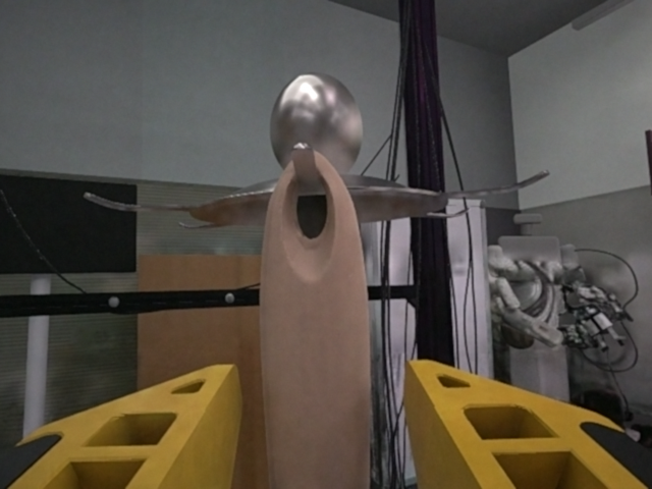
> To reach the point at (268, 253), how far do I go left or right, up or down, forward or back? Answer in cm. Round it.
left 1; up 3; forward 1
> What is the forward (approach-axis) distance from the jaw tips to the point at (431, 204)? Answer in cm. Round it. Leave out the unit.
6
> How far is the point at (431, 204) laterally from where the fingertips are? Answer in cm. Round it.
right 4
> Can you confirm the jaws are lined up with the point at (374, 204) to within 1cm?
No.
> Tell me whether the hand should shift up or down, as the wrist camera sees it, to point at the point at (431, 204).
up
